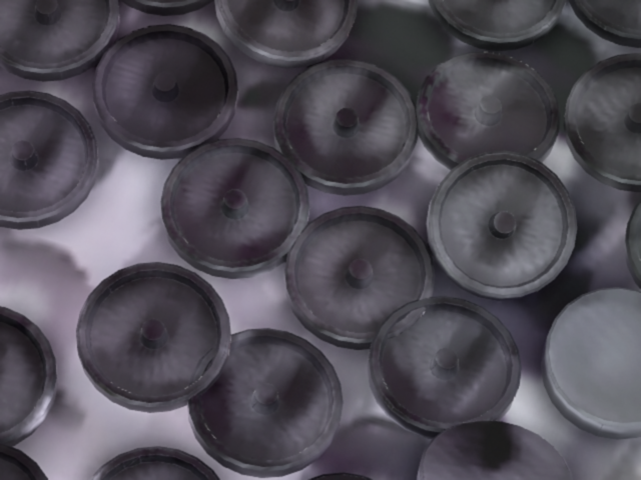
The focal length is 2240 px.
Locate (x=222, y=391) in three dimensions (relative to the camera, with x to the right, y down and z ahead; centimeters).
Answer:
(-2.2, 3.4, 50.0)

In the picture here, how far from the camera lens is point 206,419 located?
1.629 feet

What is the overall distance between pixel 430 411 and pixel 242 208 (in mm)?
65

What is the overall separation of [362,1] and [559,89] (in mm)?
53

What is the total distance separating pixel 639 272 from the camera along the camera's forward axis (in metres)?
0.51

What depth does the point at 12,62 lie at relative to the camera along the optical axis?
53.4 cm

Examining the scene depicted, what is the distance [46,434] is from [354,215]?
0.09 metres

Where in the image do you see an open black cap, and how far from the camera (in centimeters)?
[157,109], 53.3 centimeters

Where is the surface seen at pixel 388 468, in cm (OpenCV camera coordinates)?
(1.5, 5.1, 50.1)

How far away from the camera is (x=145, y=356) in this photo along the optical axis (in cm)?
50.1

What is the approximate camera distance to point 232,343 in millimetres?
503

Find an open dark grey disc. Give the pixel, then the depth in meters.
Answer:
(524, 205), 0.520 meters

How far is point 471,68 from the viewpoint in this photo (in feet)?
1.77

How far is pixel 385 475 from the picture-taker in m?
0.50

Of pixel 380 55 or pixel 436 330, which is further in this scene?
pixel 380 55

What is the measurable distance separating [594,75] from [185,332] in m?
0.12

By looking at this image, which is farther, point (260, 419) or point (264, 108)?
point (264, 108)

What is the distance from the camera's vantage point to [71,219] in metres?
0.52
